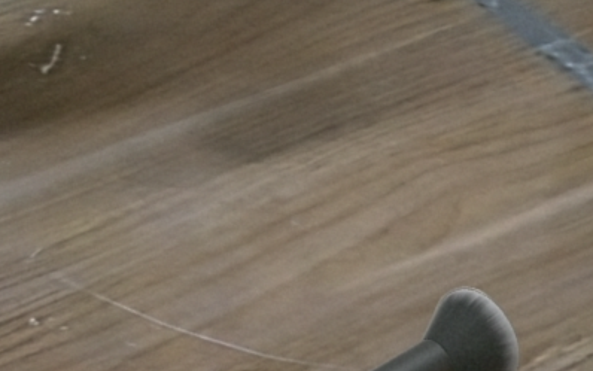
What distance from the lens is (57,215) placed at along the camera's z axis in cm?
90.4

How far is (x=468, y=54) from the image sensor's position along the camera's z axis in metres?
1.02

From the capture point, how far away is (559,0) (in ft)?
3.50

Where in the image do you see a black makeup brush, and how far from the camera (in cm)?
(479, 338), 84.5 cm

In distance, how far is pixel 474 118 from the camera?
0.99m

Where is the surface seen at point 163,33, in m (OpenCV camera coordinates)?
(-0.053, -0.060, 1.005)

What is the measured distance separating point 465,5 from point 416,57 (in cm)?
4.8

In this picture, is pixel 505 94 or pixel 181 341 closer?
pixel 181 341

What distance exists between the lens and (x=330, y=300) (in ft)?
2.92

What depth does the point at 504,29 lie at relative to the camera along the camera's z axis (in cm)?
104.4

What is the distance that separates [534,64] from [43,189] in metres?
0.22

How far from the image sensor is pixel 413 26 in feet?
3.40

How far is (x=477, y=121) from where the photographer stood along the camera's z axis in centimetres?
98.9

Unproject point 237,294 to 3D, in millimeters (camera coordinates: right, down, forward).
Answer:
(-20, 38, 885)

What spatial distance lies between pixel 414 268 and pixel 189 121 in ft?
0.36

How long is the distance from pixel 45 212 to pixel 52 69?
0.09 meters
